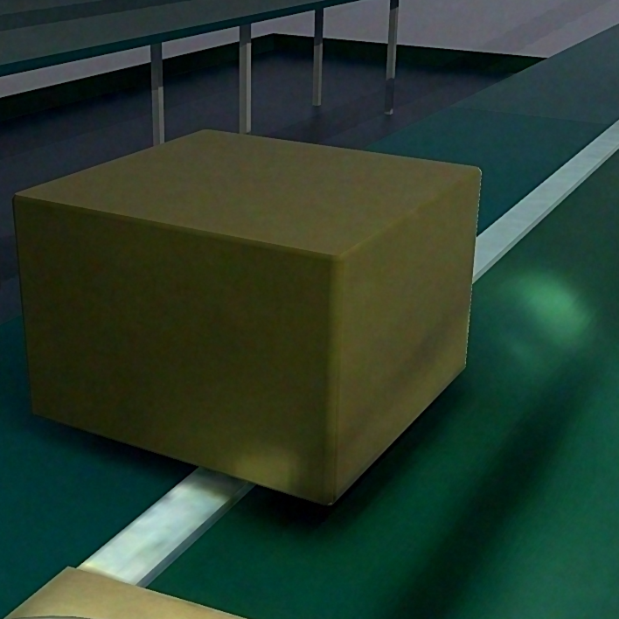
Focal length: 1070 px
> I'd like the distance from the camera to the carton @ 168,322.
[A] 817 mm [B] 561 mm
[A]
> Is pixel 617,221 nearer to the camera than pixel 497,464, or the other way round?
[A] pixel 497,464 [B] pixel 617,221
[A]
> Which one's nearer, pixel 346,220 or pixel 478,377?
[A] pixel 346,220 [B] pixel 478,377
[A]
> Any idea how far the carton @ 168,322 is from pixel 497,464?
[A] 328 mm [B] 2421 mm [C] 638 mm [D] 1243 mm
[A]
> Pixel 281,167 is it farther from camera than pixel 295,410?
[A] No [B] Yes
[B]
> Is the separation between pixel 16,400 and the camera under 500 mm?
[A] Yes [B] No
[B]
